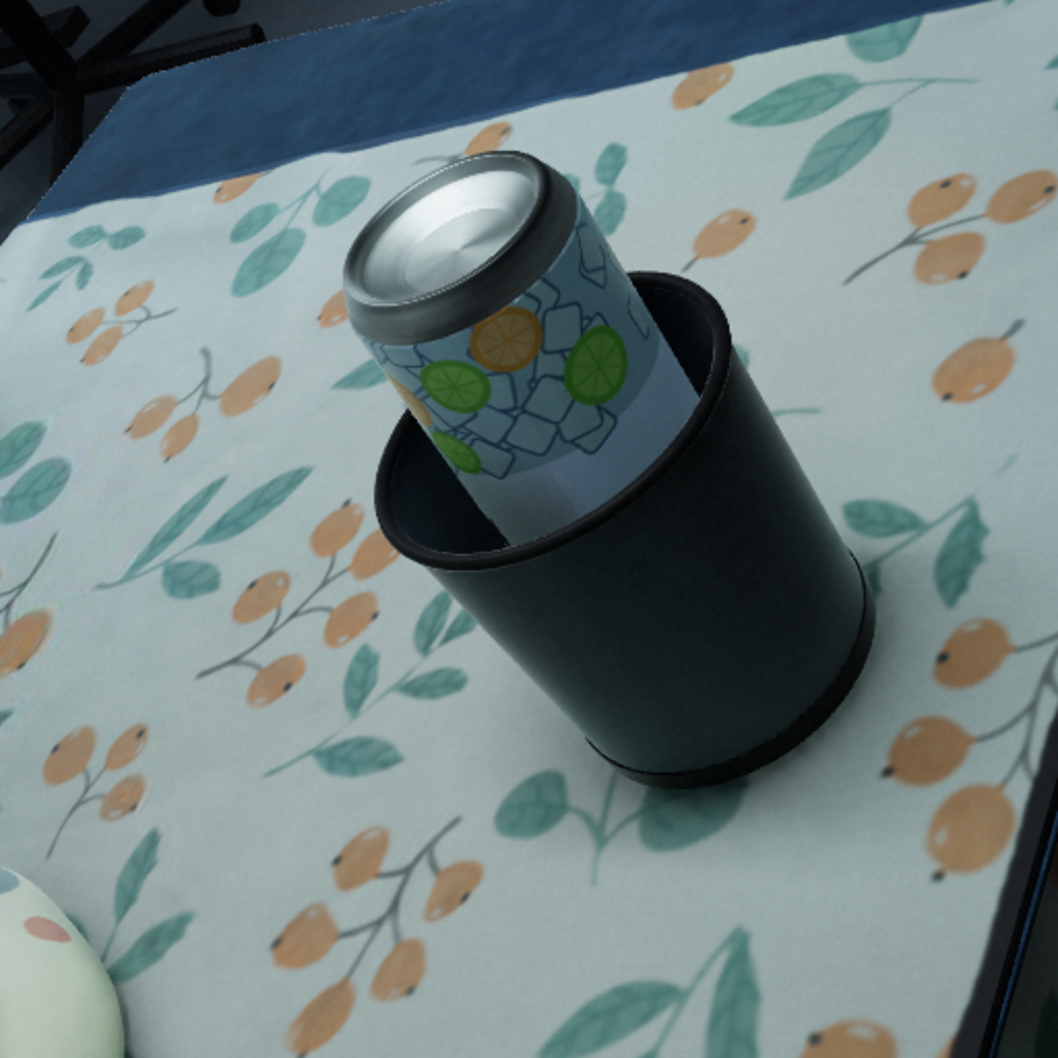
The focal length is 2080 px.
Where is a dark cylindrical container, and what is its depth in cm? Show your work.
Pixel: (767, 629)
Endpoints: (497, 642), (795, 458)
Size in pixels = sqrt((795 - 497)**2 + (642 - 458)**2) = 350 px
Actual size ~ 8.0 cm
Distance from the camera = focal length * actual size / size in pixels = 2080 * 8.0 / 350 = 47.5 cm
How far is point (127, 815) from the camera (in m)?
0.60
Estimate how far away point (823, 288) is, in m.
0.62
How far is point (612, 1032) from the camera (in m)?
0.46
